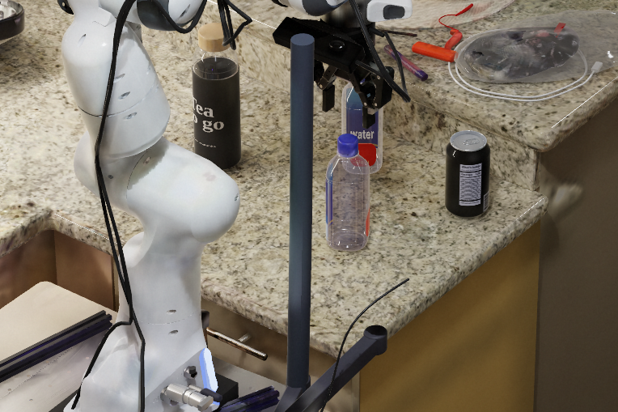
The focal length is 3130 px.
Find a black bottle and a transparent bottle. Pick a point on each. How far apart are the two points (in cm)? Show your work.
Black bottle: pixel (213, 74), depth ≈ 467.8 cm
Transparent bottle: pixel (340, 220), depth ≈ 455.6 cm
Difference in the image plane ≈ 28.6 cm
Depth difference = 467.8 - 455.6 = 12.2 cm
Total distance = √(difference in the image plane² + depth difference²) = √(28.6² + 12.2²) = 31.1 cm
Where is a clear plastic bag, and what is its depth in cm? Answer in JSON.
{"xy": [516, 42], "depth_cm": 479.7}
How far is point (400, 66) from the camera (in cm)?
432.7
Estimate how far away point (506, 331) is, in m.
4.79
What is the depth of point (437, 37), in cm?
488.1
